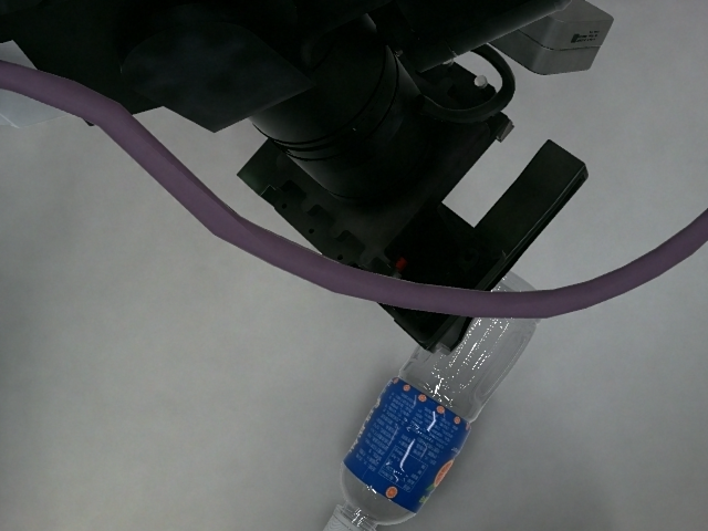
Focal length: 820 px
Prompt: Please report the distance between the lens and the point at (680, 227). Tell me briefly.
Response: Roughly 0.589m.

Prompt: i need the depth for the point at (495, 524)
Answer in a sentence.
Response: That's 0.557m.

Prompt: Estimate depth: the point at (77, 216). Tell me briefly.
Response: Around 0.638m.

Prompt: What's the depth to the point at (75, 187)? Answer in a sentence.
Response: It's 0.644m away.

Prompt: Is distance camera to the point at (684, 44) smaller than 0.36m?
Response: No.

